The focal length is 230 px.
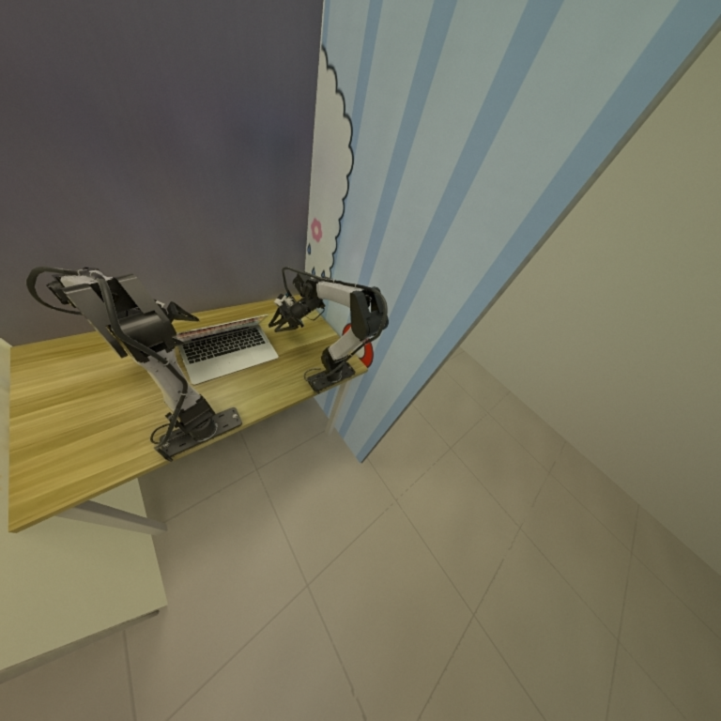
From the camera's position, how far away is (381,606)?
3.508ft

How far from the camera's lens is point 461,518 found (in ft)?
4.623

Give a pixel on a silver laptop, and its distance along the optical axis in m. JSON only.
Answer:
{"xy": [231, 345], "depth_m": 0.901}

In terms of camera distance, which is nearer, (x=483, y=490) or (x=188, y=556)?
(x=188, y=556)

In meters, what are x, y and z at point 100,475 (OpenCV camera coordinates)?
(-0.648, 0.287, 0.565)

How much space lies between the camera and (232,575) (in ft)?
3.324

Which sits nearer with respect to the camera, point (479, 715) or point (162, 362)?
point (162, 362)

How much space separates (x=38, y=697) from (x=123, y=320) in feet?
4.492

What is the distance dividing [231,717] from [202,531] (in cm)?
60.3

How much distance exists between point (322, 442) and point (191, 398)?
1.050 meters

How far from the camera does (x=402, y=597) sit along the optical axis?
110.8 cm

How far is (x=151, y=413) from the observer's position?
68.3cm

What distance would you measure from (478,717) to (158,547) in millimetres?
1528

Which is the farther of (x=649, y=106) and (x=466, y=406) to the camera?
(x=466, y=406)

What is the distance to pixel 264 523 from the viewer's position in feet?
3.797

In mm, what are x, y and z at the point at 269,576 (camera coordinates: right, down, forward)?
(-416, 994, 1041)

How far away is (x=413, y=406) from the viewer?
6.164 feet

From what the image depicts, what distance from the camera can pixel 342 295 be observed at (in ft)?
2.142
